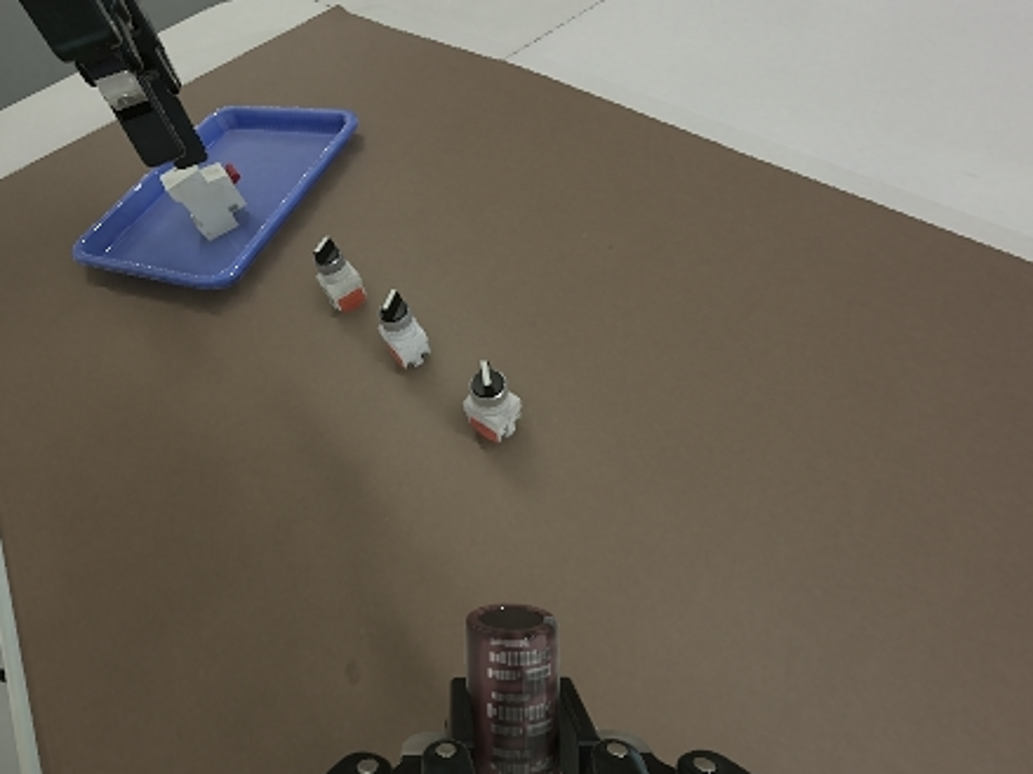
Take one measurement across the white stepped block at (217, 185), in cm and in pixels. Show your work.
True size ≈ 7.2 cm
Opposite edges: (187, 209), (237, 171)
Apparent size = √((237 − 187)² + (209 − 171)²) = 63 px
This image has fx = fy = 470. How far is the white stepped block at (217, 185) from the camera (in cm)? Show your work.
Distance from the camera = focal length × true size ÷ apparent size = 470 × 7.2 ÷ 63 = 53.7 cm
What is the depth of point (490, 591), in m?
0.322
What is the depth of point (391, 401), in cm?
41.8
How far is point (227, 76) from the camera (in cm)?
83.8
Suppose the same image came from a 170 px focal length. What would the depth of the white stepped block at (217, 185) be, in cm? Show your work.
Distance from the camera = focal length × true size ÷ apparent size = 170 × 7.2 ÷ 63 = 19.4 cm
